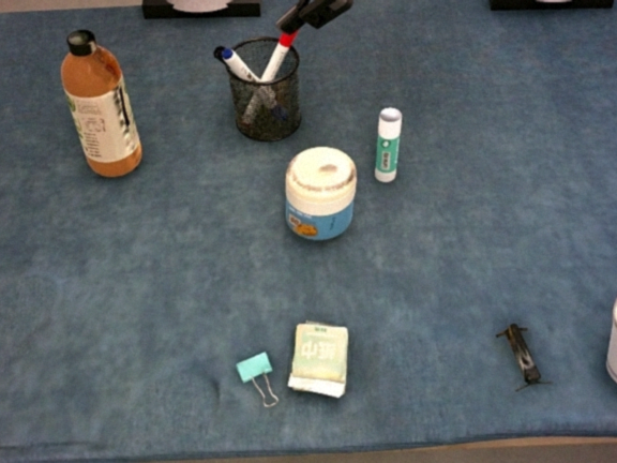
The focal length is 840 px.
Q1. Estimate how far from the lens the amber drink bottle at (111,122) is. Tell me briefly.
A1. Somewhere near 94.9 centimetres.

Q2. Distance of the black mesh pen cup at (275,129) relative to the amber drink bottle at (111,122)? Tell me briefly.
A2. About 21.2 centimetres, straight-line.

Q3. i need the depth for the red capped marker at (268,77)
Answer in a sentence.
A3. Its depth is about 102.2 centimetres.

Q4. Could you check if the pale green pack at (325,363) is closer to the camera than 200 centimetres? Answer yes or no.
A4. Yes.

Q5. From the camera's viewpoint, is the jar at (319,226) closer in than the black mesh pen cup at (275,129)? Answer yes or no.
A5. Yes.

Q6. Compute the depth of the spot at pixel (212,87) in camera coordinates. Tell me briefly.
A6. 112.0 centimetres from the camera.

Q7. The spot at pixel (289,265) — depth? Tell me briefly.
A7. Maybe 92.2 centimetres.

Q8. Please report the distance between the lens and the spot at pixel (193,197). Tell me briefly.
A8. About 99.2 centimetres from the camera.

